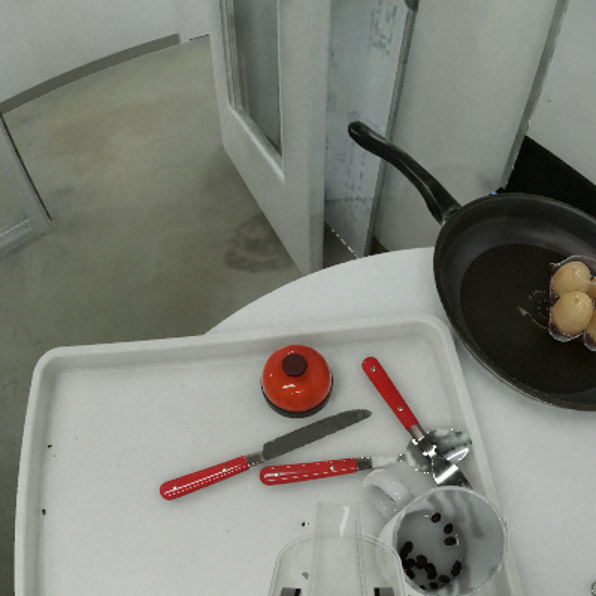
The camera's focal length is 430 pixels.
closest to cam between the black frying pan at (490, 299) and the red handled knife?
red handled knife

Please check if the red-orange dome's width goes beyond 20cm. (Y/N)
N

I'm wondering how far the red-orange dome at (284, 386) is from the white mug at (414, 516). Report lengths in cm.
16.3

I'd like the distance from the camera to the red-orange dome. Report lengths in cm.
37.7

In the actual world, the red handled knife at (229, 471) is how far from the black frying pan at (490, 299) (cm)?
34.5

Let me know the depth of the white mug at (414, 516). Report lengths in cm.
34.2

